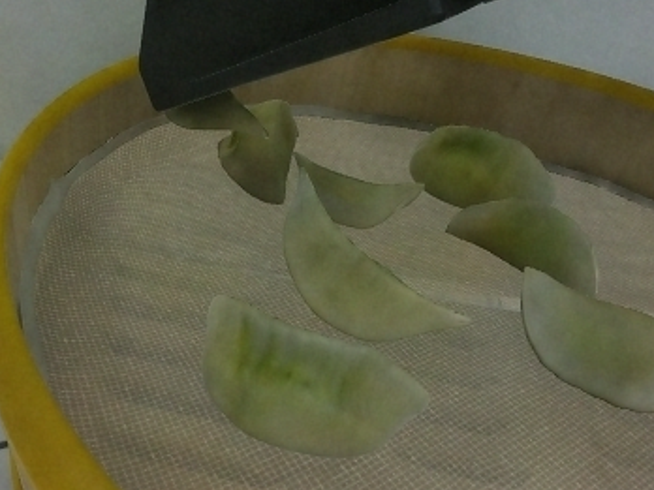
How long would a straight line from the spot at pixel (628, 316) to the green dumpling @ (622, 367) be? Give it in centimetres.
Answer:
1.4cm.
Looking at this photo, is the green dumpling @ (622, 367) farther from the camera than the spot at pixel (190, 27)? Yes or no?
Answer:
Yes.
Distance of the spot at pixel (583, 79) from the lens? Give it in centimetres.
Answer:
25.2cm.
Is it the spot at pixel (529, 254) or the spot at pixel (303, 385) that's farther from the camera?
Answer:
The spot at pixel (529, 254).
